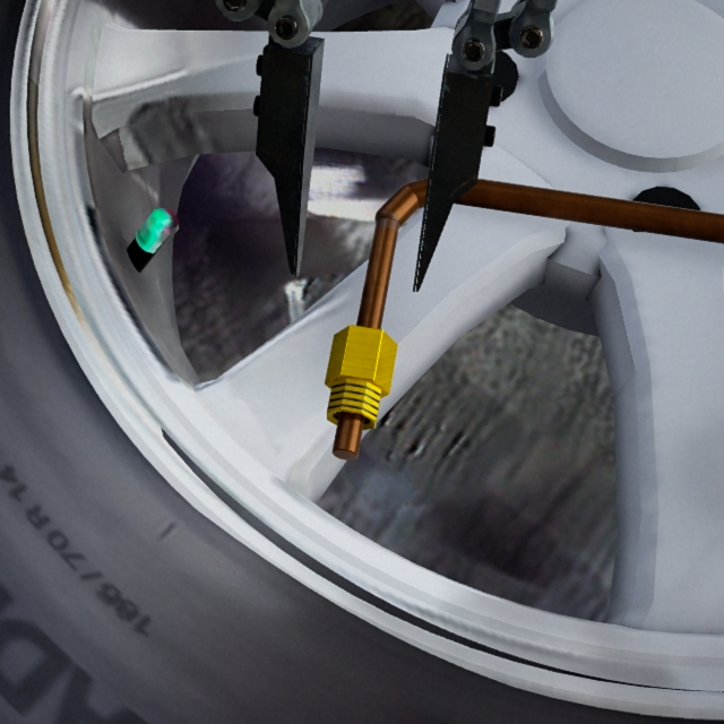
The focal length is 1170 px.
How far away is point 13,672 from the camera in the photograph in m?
0.27

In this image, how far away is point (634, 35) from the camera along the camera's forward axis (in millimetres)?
366

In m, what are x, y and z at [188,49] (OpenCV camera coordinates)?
(-0.054, -0.097, 0.364)

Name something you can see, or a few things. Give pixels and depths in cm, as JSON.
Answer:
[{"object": "nut", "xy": [355, 347], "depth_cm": 30.5}]

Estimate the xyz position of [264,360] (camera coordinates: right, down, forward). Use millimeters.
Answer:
(-27, 0, 322)

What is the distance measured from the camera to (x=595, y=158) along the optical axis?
1.168 ft

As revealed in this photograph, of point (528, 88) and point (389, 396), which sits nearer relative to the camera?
point (389, 396)

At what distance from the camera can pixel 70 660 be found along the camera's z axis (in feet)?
0.88

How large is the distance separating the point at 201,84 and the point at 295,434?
118mm

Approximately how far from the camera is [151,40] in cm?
36.8

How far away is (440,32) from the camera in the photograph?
0.37m

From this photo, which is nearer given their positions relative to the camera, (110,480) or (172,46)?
(110,480)

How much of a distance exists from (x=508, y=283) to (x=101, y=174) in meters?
0.13

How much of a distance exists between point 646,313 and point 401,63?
0.360ft

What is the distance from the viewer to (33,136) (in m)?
0.34

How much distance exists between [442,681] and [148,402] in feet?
0.35

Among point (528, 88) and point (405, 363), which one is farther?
point (528, 88)

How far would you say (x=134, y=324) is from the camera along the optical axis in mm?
324
